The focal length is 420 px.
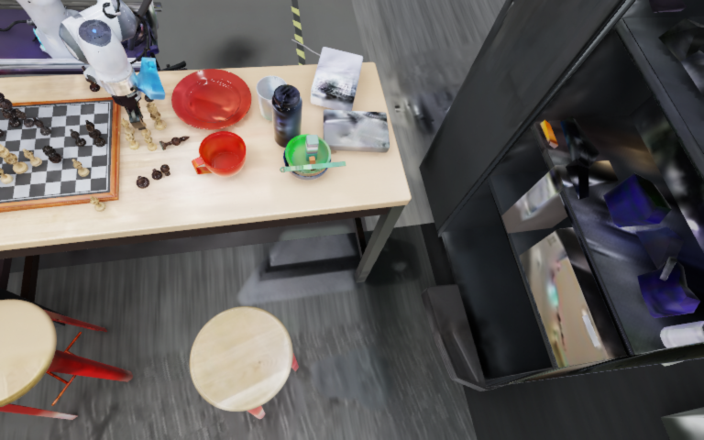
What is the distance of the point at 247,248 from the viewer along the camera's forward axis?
225.5 cm

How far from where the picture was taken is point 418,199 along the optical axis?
251.1cm

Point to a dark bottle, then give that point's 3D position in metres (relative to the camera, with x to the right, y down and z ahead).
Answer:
(287, 119), at (-0.192, -0.298, 1.249)

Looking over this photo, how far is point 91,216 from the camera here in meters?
1.205

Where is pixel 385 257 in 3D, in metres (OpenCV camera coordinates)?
(0.186, 0.207, 2.338)

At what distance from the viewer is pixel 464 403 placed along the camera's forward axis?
6.768ft

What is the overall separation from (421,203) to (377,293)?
0.623 metres

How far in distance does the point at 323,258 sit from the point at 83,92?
4.337 feet

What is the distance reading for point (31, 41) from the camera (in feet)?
5.050

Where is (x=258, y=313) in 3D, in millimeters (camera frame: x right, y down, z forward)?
(-323, 326, 1458)

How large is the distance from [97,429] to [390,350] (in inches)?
53.44

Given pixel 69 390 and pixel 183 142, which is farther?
pixel 69 390

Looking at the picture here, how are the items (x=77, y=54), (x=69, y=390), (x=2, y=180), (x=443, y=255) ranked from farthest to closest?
(x=443, y=255) → (x=69, y=390) → (x=2, y=180) → (x=77, y=54)

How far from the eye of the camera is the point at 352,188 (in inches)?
53.39

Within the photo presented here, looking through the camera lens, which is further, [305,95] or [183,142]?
[305,95]

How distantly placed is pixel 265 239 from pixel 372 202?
1.099 metres

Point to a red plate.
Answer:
(206, 101)

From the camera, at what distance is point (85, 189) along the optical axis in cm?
121.6

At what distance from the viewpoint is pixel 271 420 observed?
1.930 m

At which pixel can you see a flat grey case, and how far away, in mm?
(353, 130), 1406 mm

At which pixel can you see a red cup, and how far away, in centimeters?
(223, 148), 134.2 centimeters
